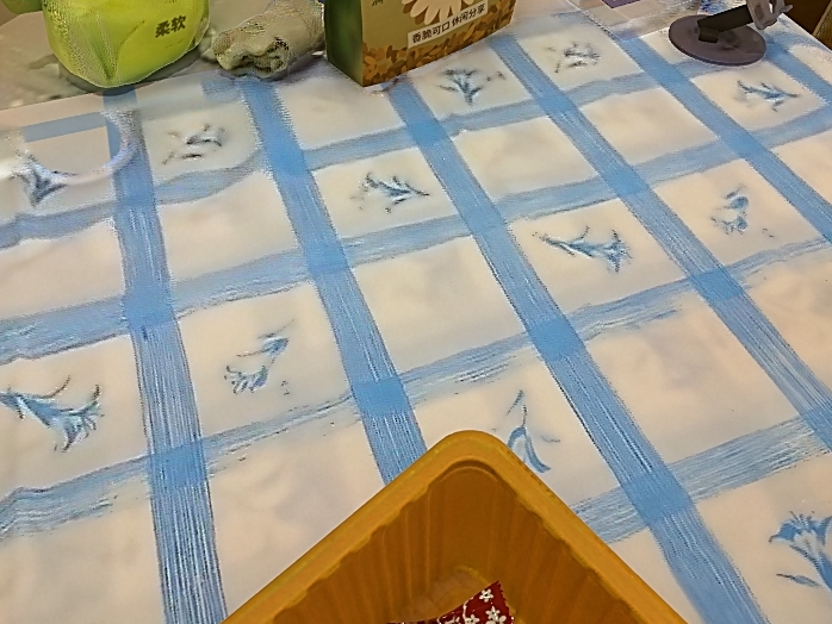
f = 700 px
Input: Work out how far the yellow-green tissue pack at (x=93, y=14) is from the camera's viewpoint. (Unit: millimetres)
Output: ~565 millimetres
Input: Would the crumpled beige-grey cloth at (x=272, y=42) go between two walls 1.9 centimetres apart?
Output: No
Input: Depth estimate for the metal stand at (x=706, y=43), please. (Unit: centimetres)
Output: ~67.2 centimetres
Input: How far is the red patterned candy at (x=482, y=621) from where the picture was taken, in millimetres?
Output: ~316 millimetres
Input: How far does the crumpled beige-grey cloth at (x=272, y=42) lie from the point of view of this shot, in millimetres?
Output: ~606 millimetres
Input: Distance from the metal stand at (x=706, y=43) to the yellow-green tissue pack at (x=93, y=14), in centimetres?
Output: ~54.6 centimetres
